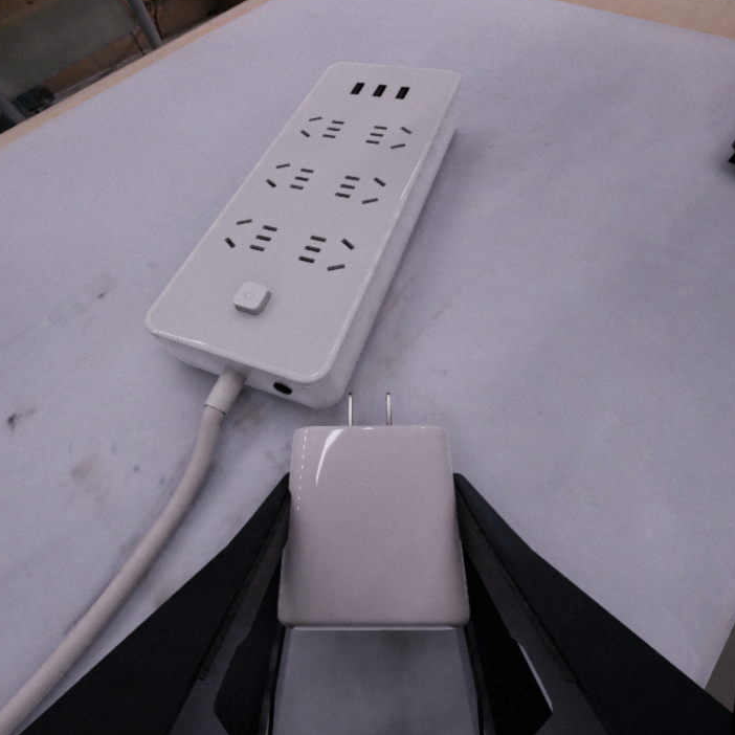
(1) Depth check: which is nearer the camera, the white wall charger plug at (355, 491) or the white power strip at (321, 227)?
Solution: The white wall charger plug.
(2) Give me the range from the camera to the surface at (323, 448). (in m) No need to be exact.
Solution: 0.10 metres.
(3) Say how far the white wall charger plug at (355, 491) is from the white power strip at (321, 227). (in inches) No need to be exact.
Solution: 5 inches.
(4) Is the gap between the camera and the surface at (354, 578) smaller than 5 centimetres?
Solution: No.
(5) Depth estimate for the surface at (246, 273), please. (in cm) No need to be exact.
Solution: 15 centimetres.
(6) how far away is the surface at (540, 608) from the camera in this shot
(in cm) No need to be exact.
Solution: 6 centimetres.
